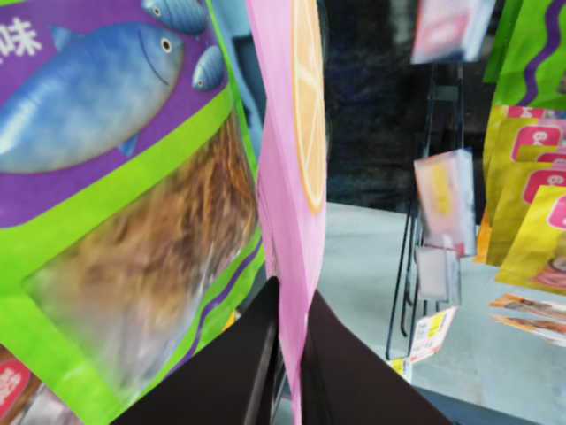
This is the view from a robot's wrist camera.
The distance between the lens and the blank price tag holder located at (432, 269) is 31.5 cm.
The Euclidean distance from the snack packet located at (539, 326) to the spot at (482, 20) measures 39.6 cm.
Relative to the camera, the snack packet located at (539, 326) is deeper than the candy packet located at (299, 172) by 37.7 cm.
The photo places the spot at (207, 128) at a depth of 17.7 cm.
From the lens, the spot at (311, 162) is about 6.5 cm away.
The distance from the candy packet located at (299, 172) to the spot at (199, 285) is 16.3 cm.
The photo places the spot at (199, 285) at a depth of 20.4 cm.
